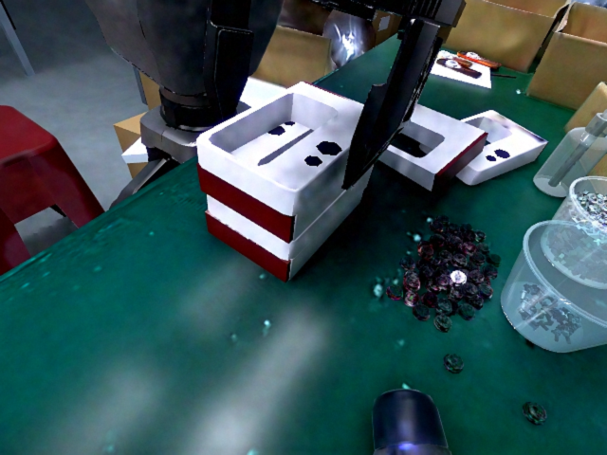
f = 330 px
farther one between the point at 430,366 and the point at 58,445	the point at 430,366
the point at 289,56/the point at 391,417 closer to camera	the point at 391,417
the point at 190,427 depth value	14.6 cm
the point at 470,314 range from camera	19.5 cm
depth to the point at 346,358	17.4 cm
